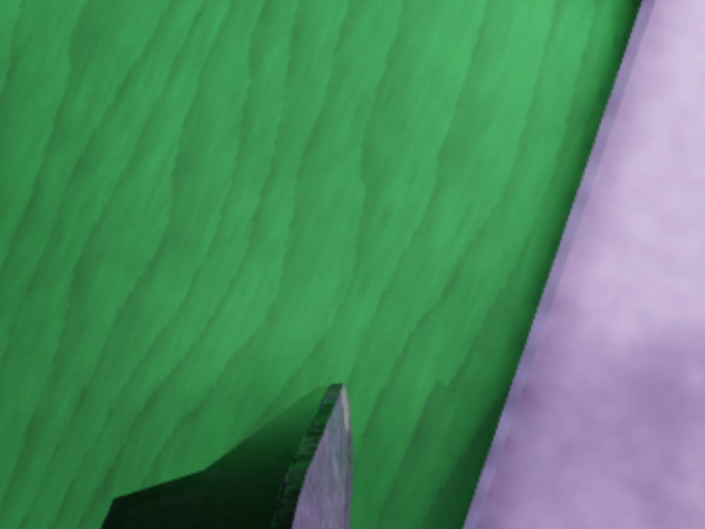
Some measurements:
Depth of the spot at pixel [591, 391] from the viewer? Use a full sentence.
The scene depth at the spot at pixel [591, 391] is 15.3 cm.
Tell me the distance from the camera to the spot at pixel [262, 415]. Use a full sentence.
The camera sees the spot at pixel [262, 415] at a depth of 16.2 cm.
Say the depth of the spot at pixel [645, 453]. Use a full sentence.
The estimated depth of the spot at pixel [645, 453] from the camera is 15.2 cm.
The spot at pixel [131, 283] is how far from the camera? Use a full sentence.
The spot at pixel [131, 283] lies at roughly 16.5 cm from the camera.
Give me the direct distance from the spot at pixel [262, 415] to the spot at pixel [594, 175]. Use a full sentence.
The straight-line distance between the spot at pixel [262, 415] and the spot at pixel [594, 175] is 4.1 cm.
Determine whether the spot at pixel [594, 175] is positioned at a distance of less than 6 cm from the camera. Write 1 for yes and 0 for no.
0
